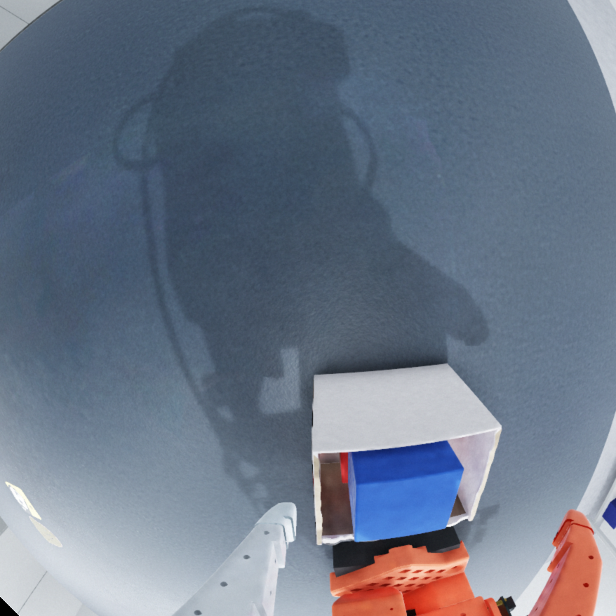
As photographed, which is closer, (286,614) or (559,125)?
(559,125)

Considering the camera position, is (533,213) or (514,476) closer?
(533,213)

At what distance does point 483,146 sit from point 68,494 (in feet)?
1.191

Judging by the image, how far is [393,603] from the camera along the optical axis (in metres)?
0.101

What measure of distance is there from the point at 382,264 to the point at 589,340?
136 mm

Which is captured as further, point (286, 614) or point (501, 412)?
point (286, 614)

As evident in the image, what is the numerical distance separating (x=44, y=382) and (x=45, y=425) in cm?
4.1

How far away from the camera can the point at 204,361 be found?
0.127m

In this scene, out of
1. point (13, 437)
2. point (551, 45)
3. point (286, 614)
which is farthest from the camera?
point (286, 614)

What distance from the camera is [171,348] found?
0.127 m

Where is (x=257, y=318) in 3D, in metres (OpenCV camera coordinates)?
(-0.021, 0.004, 0.122)

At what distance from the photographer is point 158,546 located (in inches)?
6.50

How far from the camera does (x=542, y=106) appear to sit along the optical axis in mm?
94

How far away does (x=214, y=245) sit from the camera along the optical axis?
0.382 feet

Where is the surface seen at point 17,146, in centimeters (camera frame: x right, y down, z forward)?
(-18.6, -9.8, 10.7)

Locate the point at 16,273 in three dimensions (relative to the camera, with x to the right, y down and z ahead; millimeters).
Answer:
(-180, -19, 123)

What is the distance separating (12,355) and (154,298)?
0.465ft

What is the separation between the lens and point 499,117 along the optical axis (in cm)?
9.8

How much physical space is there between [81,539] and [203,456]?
0.239 meters

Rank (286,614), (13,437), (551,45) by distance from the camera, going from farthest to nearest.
1. (286,614)
2. (13,437)
3. (551,45)

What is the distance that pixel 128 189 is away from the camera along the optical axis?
0.112 metres

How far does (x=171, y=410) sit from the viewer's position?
0.134 metres

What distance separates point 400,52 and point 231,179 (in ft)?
0.311
